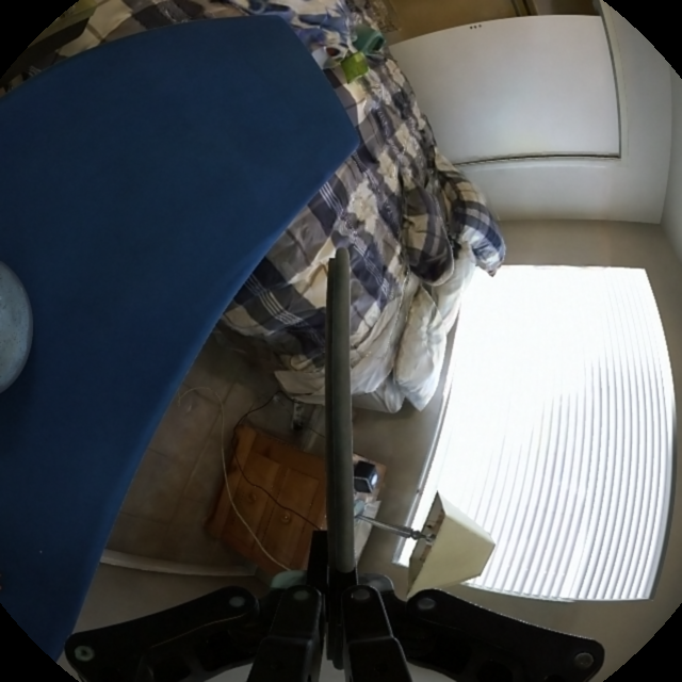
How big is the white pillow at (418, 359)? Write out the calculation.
Real size ~ 42.1 cm
Edge pixels: (409, 400), (432, 300)
Size in pixels = sqrt((432 - 409)**2 + (400 - 300)**2) = 103 px
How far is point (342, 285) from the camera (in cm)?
10.7
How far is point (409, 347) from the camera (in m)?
1.04
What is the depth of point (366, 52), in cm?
77.1
